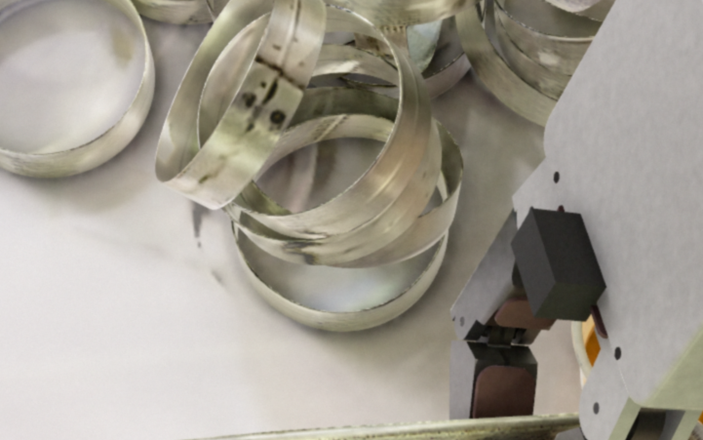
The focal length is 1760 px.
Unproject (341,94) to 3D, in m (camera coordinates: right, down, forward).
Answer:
(-0.006, -0.073, 1.026)

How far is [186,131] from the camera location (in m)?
0.98

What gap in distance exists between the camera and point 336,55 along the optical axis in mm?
977

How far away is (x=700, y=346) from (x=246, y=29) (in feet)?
1.27

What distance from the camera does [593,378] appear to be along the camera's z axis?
0.71 metres

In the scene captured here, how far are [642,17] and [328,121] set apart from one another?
0.35 metres

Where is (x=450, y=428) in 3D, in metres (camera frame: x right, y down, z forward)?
(0.045, 0.095, 0.803)

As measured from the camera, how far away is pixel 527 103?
1.00 metres

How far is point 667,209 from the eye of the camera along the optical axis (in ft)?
2.19

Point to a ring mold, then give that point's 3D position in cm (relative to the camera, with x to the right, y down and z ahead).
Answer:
(113, 142), at (-13.9, -4.5, 103.0)

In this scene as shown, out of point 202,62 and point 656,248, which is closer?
point 656,248

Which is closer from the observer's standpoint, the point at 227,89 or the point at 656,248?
the point at 656,248

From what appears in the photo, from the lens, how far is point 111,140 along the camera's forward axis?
1025 millimetres

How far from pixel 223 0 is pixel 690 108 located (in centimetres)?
45.7

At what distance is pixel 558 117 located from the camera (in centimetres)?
75.6

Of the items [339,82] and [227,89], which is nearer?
[227,89]

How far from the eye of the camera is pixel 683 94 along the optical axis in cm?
66.4
